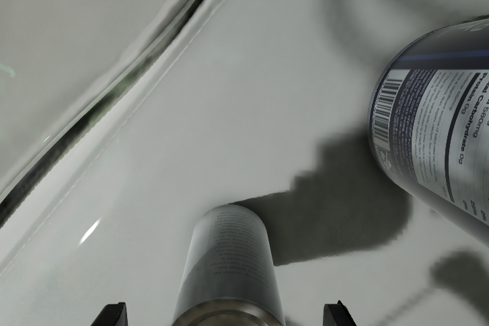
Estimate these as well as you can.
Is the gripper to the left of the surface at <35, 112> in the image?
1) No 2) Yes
1
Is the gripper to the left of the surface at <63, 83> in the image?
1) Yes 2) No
2
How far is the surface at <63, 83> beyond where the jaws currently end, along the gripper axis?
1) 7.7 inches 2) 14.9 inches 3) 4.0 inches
3
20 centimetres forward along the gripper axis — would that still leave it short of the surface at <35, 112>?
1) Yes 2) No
2
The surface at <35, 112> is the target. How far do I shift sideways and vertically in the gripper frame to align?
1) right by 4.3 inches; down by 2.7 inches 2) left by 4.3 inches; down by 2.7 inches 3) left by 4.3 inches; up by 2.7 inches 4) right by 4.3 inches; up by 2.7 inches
3
